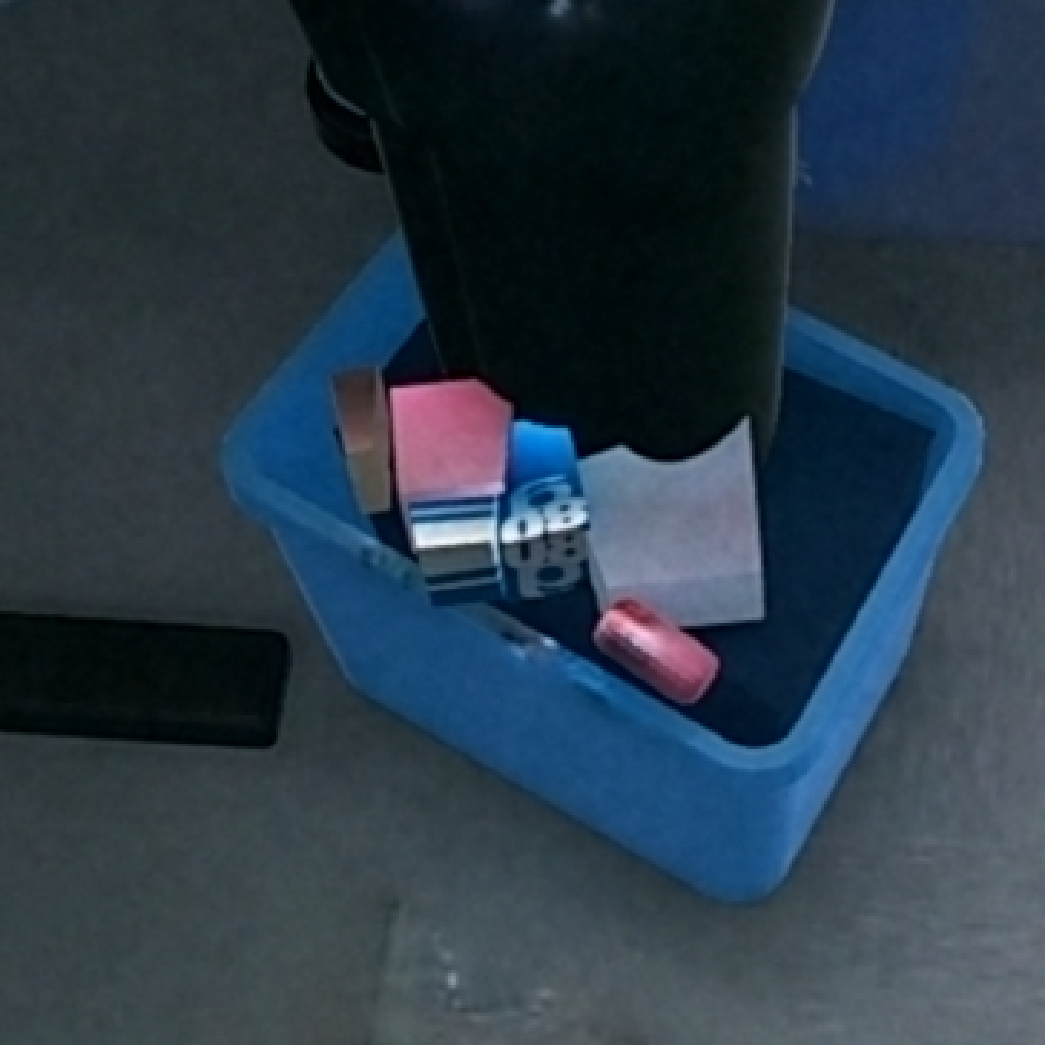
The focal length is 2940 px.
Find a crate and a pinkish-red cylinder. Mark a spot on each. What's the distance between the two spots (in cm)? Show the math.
Crate: pixel (406, 615), depth ≈ 154.9 cm
Pinkish-red cylinder: pixel (681, 681), depth ≈ 142.4 cm
Offset across the image ≈ 16.2 cm
Depth offset = 154.9 − 142.4 = 12.5 cm
Straight-line distance = √(offset across the image² + depth offset²) = √(16.2² + 12.5²) = 20.5 cm
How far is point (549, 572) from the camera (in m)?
1.48
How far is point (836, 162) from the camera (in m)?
1.65
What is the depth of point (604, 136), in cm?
134.6
